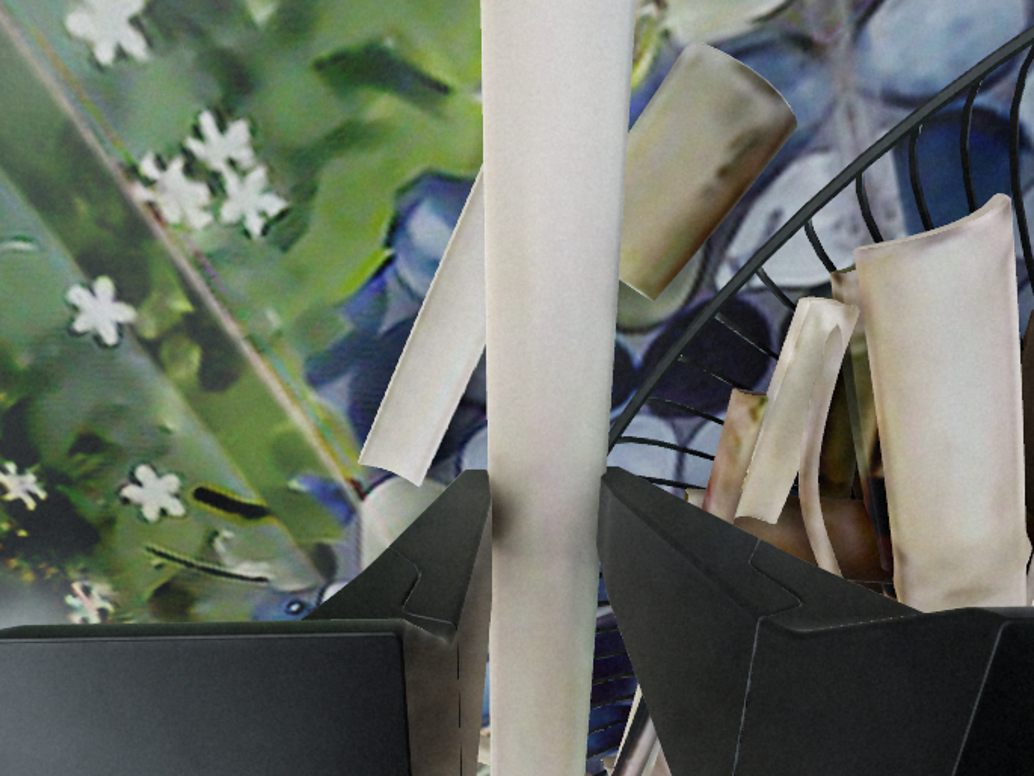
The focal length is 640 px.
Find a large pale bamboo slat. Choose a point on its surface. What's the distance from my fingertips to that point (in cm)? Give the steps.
Where the fingertips would meet: pixel (532, 498), depth ≈ 11.0 cm
Large pale bamboo slat: pixel (930, 299), depth ≈ 14.5 cm
Forward = object depth - fingertip depth = 14.5 - 11.0 = 3.5 cm
Right of the fingertips ≈ 9.5 cm
Down from the fingertips ≈ -3.9 cm
Total distance = sqrt(forward^2 + right^2 + down^2) = sqrt(3.5^2 + 9.5^2 + (-3.9)^2) = 10.8 cm
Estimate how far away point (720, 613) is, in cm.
6.5
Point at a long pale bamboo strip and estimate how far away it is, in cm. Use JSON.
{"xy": [556, 269], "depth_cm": 8.8}
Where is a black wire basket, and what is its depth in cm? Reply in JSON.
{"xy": [971, 82], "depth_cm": 12.0}
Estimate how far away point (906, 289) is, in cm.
14.5
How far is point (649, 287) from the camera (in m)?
0.190
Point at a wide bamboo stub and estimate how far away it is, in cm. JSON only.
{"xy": [692, 189], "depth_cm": 17.6}
